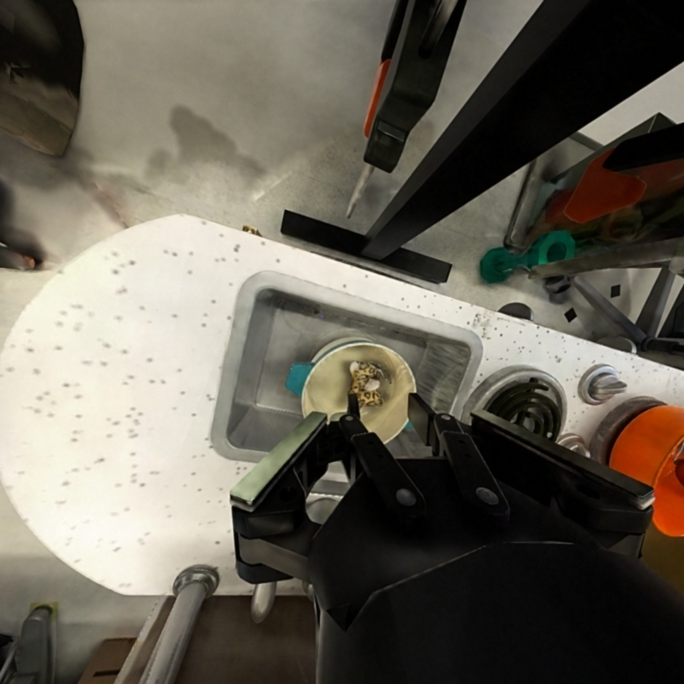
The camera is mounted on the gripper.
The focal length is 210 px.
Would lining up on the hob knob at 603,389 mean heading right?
Yep.

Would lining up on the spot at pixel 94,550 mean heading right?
Nope.

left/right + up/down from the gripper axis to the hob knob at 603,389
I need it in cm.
right by 27.4, then down by 1.7

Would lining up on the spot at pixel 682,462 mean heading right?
Yep.

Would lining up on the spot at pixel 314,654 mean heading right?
Nope.

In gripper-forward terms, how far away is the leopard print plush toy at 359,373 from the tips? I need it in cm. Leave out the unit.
8.2

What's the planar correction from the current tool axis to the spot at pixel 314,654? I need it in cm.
left by 6.0, then down by 27.9

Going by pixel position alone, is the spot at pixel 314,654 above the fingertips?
Nope.

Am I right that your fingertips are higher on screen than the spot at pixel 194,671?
Yep.

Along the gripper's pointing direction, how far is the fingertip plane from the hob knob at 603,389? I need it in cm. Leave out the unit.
7.1

